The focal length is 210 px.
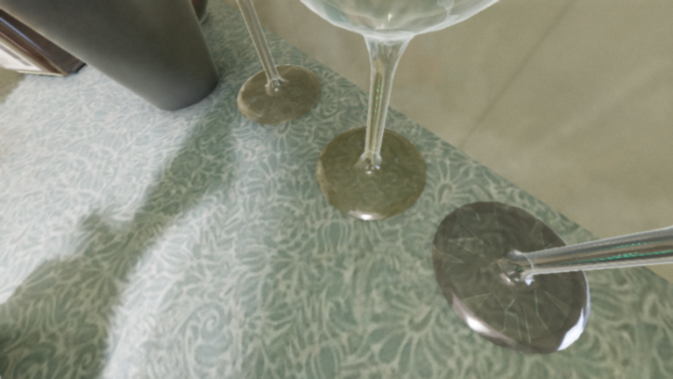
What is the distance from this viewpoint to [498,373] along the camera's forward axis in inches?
3.31

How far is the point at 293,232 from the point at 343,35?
13.4cm

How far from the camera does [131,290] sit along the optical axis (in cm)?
10.9

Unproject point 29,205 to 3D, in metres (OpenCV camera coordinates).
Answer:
(-0.205, 0.011, 0.137)

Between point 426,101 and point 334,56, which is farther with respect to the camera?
point 334,56

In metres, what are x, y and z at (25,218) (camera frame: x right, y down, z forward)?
(-0.201, 0.019, 0.133)

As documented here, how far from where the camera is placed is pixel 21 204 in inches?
5.43

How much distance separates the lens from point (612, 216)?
9.3 centimetres

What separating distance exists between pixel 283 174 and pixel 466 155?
4.58 inches

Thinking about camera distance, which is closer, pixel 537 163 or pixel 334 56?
pixel 537 163

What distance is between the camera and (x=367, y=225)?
11.4 cm

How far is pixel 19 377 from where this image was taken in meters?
0.10

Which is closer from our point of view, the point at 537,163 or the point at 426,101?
the point at 537,163

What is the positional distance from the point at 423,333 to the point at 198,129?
19.1cm

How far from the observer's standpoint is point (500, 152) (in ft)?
0.37

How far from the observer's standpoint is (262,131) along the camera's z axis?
0.491 ft

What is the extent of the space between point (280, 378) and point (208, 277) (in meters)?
0.06
